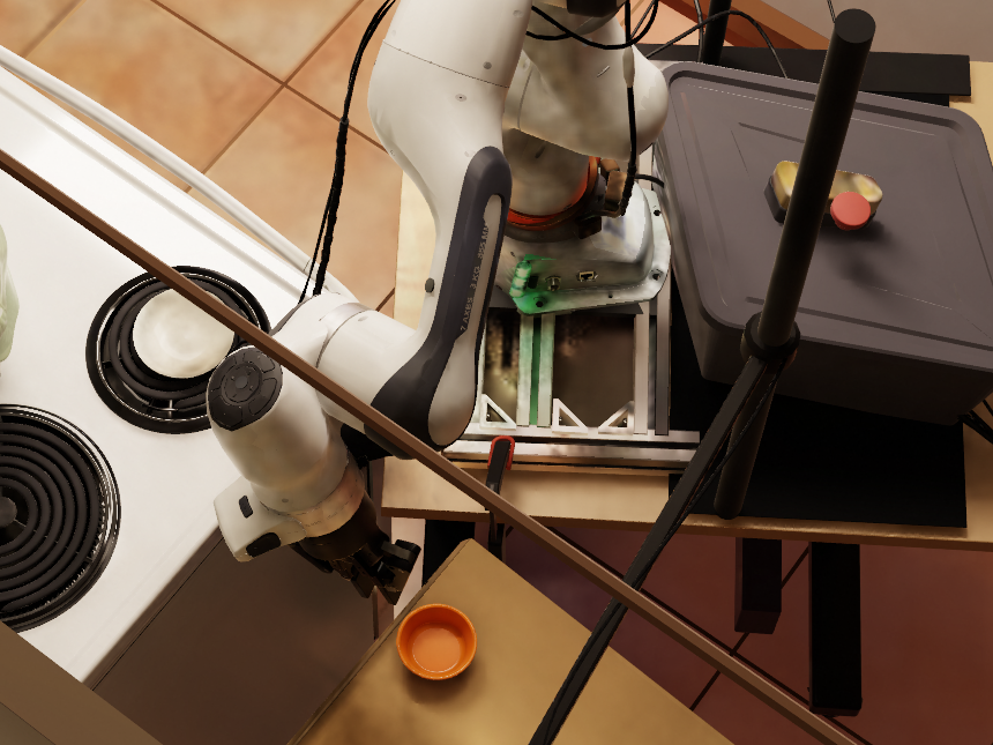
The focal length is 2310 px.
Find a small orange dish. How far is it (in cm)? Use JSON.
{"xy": [445, 642], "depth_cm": 223.3}
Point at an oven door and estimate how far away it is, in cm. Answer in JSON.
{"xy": [62, 94], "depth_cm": 257.3}
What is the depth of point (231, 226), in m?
2.422
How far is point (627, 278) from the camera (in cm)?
252.6
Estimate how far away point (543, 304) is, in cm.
253.2
